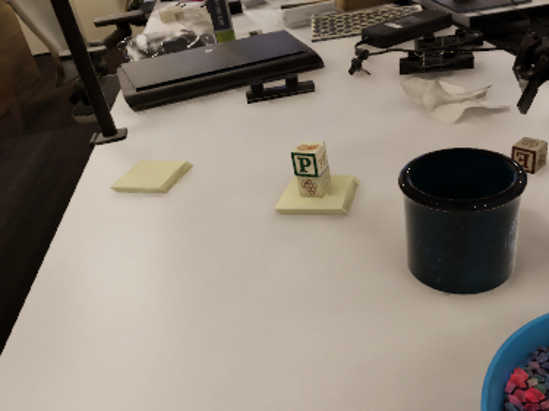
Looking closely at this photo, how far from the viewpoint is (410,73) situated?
37.08 inches

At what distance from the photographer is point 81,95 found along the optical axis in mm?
1929

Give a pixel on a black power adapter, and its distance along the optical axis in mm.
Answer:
(384, 38), 1107 mm

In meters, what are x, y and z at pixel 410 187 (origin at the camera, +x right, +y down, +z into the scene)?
(0.111, -0.014, 0.420)

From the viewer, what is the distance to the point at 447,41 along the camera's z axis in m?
1.012

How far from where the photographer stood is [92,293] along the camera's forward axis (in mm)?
542

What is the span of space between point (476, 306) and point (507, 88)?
1.706 feet

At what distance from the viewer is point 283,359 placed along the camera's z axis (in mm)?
415

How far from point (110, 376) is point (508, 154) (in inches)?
19.95

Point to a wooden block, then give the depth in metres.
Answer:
(309,166), 0.578 metres

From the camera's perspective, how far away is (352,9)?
1.502 m

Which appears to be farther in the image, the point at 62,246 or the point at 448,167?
the point at 62,246

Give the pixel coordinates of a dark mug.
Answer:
(463,185)

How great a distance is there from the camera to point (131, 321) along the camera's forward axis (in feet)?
1.618

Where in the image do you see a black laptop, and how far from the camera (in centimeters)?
[275,53], 109.6 centimeters

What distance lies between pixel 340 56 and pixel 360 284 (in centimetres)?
76.0

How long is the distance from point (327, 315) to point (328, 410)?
0.097m

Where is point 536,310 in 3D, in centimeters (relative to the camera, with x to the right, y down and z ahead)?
(21.2, 8.5, 40.3)

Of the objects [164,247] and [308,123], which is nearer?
[164,247]

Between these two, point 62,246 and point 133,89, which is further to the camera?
point 133,89

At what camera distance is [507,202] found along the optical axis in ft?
1.263
